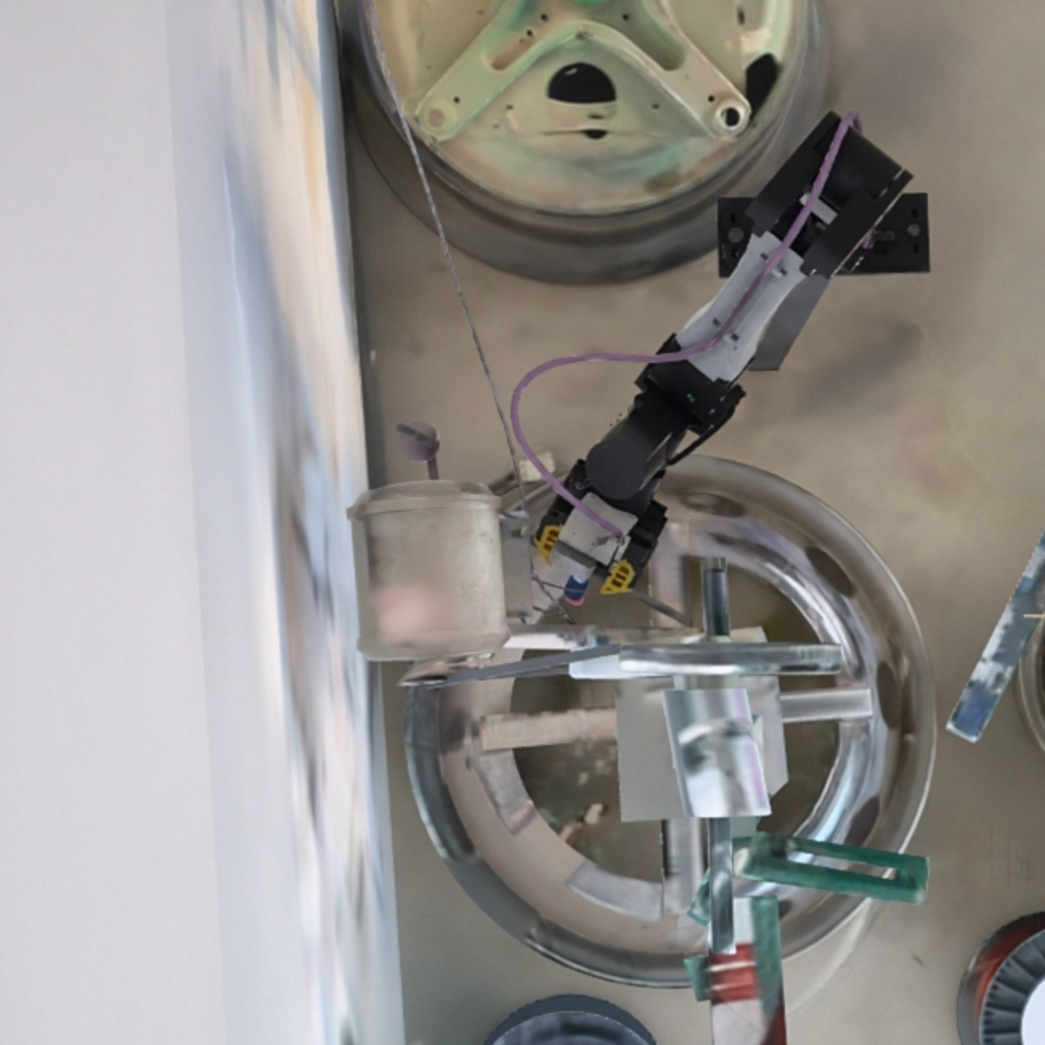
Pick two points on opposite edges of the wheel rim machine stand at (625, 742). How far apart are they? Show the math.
Physical size: about 63.4 cm
Endpoints: (404, 717), (930, 778)
Size in pixels = sqrt((930 - 404)^2 + (778 - 717)^2) = 530 px
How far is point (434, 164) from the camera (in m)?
3.225
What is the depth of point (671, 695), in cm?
230.2
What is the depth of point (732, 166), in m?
3.218
